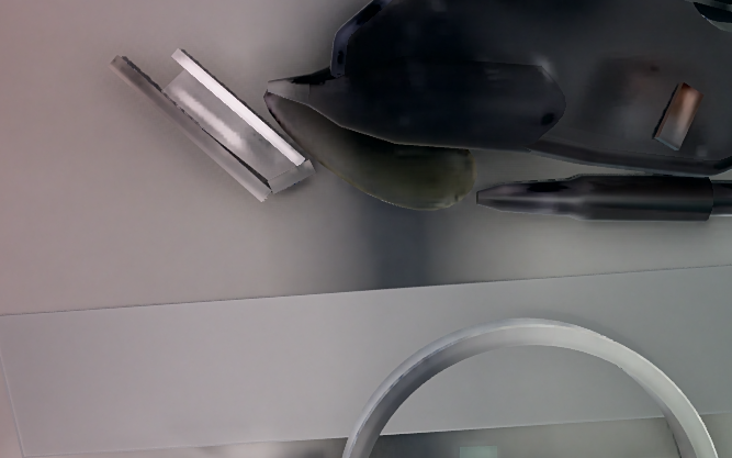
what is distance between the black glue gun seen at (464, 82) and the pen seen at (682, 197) 5.6 centimeters
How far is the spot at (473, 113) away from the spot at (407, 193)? 2.6 centimeters
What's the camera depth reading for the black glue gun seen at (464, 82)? 21.3 centimeters
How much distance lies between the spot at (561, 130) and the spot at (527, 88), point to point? 1.2 centimeters
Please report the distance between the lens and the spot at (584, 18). 21.7 centimeters
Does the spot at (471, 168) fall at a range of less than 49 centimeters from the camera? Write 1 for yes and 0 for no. 1
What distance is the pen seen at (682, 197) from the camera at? 22.4 centimeters
